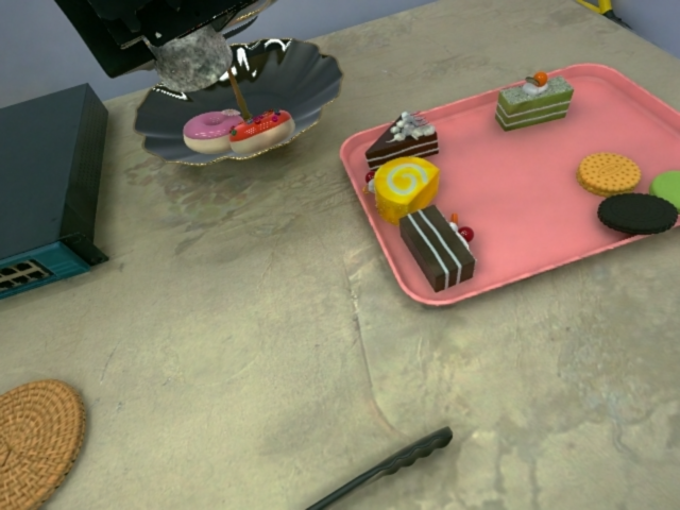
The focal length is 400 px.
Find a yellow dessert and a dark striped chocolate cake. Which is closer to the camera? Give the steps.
Yellow dessert: pixel (397, 193), depth: about 33.5 cm
Dark striped chocolate cake: pixel (440, 268), depth: about 29.4 cm
Compare the depths: 29.4 < 33.5
Closer to the camera: dark striped chocolate cake
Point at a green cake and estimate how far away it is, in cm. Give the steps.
Location: (528, 102)
Opposite edges: (527, 76), (539, 123)
Apparent size = sqrt((539 - 527)^2 + (123 - 76)^2) = 49 px
Physical size: about 4.8 cm
Distance from the camera = focal length * physical size / apparent size = 400 * 4.8 / 49 = 39.2 cm
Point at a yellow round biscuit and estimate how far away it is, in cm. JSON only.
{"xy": [595, 168], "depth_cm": 34.4}
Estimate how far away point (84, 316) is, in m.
0.352
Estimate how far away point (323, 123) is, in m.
0.466
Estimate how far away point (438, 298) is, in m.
0.306
